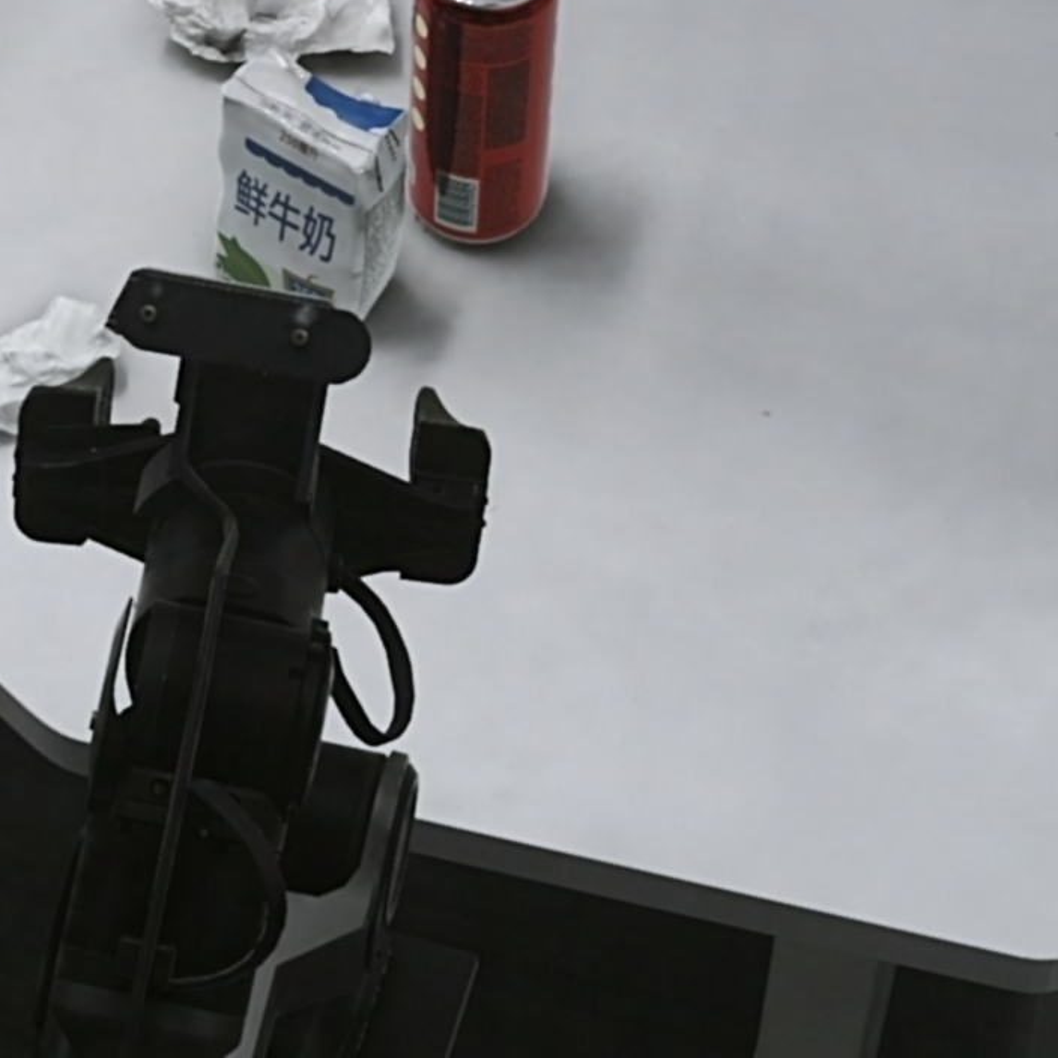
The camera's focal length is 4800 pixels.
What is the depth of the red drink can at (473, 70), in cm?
186.7
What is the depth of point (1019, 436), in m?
1.88
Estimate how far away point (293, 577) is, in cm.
143.9
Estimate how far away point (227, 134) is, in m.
1.86
